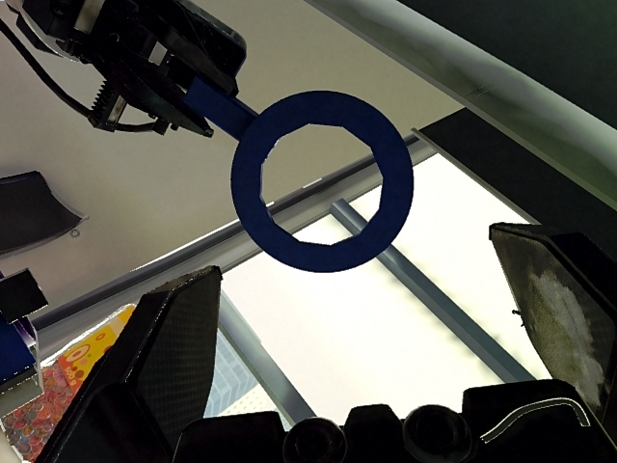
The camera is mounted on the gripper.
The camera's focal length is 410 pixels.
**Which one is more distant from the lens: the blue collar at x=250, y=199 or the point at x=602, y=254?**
the blue collar at x=250, y=199

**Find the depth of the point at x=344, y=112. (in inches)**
5.8 in

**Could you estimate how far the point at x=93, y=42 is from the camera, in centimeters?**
18.4 cm

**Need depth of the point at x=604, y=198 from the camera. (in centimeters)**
168.4 cm

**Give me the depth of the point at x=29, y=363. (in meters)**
0.230 m

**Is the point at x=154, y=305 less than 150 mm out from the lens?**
yes

